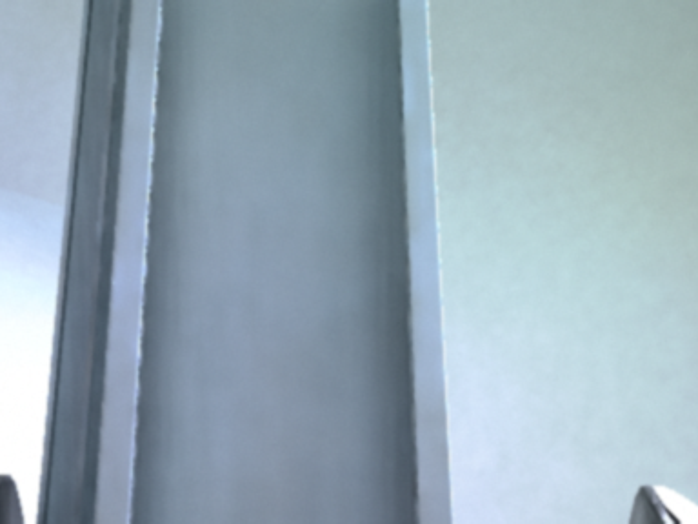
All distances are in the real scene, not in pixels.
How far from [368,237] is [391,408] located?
0.02 meters

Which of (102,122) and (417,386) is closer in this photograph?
(417,386)

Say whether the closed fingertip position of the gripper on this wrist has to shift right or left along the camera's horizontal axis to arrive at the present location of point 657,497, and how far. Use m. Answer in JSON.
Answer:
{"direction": "right", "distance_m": 0.037}

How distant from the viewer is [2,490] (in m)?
0.09

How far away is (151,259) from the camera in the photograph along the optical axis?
0.11m

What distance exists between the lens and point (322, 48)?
0.399 feet

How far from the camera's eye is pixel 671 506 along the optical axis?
93mm

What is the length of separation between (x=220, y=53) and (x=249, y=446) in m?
0.05

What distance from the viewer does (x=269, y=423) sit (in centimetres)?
10.5

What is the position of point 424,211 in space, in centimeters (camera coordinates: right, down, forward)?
(0.8, -0.6, 9.6)

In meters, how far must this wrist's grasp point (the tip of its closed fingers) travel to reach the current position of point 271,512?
0.006

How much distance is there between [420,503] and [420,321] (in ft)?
0.06

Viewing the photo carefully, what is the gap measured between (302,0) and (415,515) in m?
0.07

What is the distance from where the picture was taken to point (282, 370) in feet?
0.35

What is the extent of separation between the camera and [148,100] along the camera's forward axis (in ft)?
0.32

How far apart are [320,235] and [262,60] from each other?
2.7 centimetres

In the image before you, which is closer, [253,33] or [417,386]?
[417,386]

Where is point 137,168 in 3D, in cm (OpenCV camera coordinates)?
(-2.4, -1.0, 9.5)

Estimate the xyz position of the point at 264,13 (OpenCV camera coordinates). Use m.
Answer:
(-0.012, -0.036, 0.123)

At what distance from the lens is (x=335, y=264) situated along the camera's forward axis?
112mm

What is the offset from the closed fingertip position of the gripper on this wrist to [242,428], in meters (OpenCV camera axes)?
(-0.009, -0.011, 0.006)

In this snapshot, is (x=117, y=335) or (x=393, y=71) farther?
(x=393, y=71)

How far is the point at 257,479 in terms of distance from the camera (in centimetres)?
10.3

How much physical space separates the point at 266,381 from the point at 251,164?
1.16 inches
